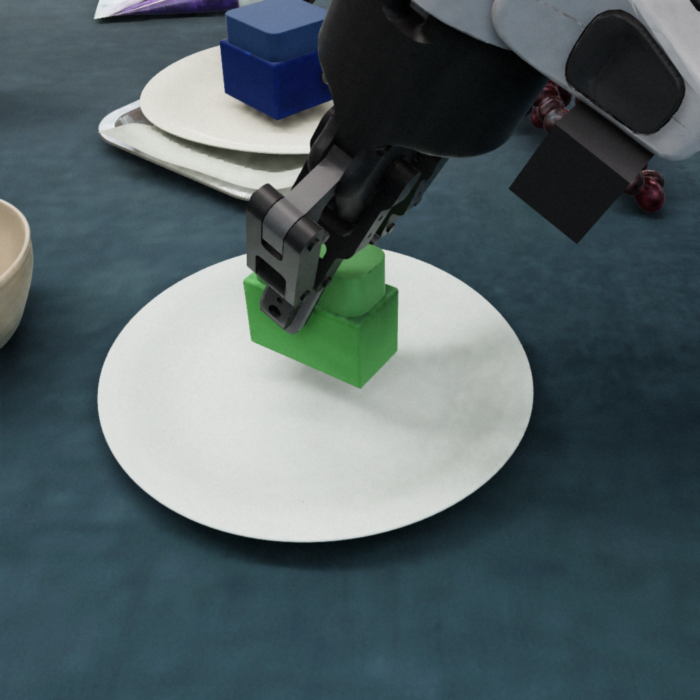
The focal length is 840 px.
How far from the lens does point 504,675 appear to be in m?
0.303

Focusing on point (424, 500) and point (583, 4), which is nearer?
point (583, 4)

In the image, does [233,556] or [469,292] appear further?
[469,292]

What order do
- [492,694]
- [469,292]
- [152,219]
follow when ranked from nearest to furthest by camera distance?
1. [492,694]
2. [469,292]
3. [152,219]

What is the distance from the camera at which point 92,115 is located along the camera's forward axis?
65.3 centimetres

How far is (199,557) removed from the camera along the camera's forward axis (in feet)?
1.122

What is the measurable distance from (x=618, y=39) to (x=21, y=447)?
0.306 m

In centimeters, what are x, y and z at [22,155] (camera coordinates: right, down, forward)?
(-23.4, -13.9, 60.4)

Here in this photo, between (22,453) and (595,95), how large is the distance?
0.959 ft

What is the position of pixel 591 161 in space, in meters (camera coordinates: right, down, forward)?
(0.063, -0.049, 0.222)

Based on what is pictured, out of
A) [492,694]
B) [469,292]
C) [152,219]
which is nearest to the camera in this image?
[492,694]

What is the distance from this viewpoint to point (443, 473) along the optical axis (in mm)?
358

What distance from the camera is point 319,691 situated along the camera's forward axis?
0.299 m

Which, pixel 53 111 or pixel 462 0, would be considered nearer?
pixel 462 0

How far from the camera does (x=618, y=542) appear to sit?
347mm

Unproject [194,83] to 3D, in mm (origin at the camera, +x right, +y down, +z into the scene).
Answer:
(-122, -209, 661)

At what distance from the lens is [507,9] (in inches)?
8.54

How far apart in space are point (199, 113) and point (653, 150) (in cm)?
46.3

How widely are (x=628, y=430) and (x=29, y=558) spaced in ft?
0.886

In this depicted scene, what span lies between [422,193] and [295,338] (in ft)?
0.291

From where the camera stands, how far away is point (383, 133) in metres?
0.266

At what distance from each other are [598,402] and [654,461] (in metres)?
0.042

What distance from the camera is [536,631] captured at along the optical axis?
31.6 centimetres
